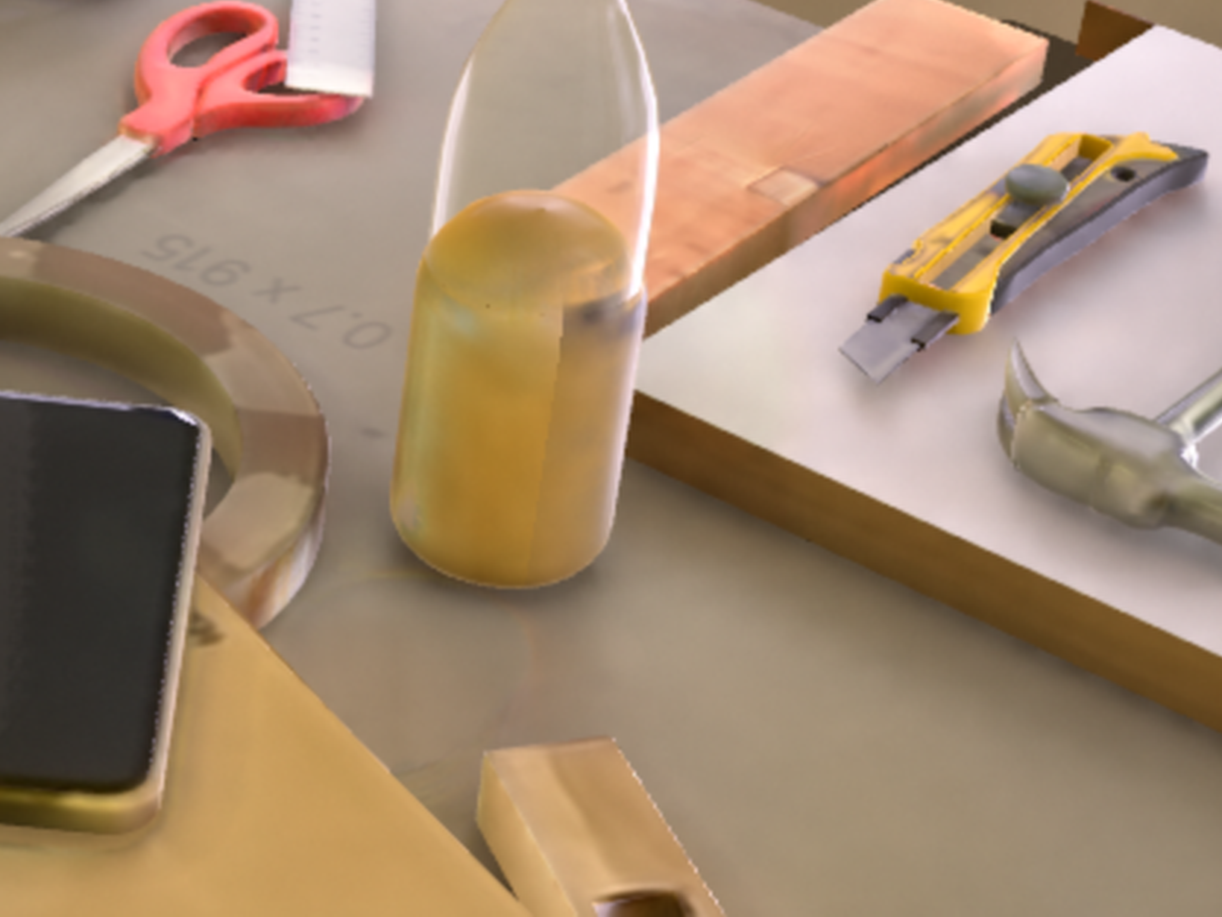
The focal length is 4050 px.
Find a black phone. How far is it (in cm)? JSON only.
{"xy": [30, 631], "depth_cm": 89.4}
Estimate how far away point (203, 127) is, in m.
1.275
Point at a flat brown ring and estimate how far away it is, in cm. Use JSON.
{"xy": [209, 373], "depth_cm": 111.4}
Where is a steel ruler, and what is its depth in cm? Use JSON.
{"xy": [329, 65], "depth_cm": 131.1}
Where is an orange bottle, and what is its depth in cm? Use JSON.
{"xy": [514, 329], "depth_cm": 102.9}
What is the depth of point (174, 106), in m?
1.274
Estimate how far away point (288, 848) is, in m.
0.852
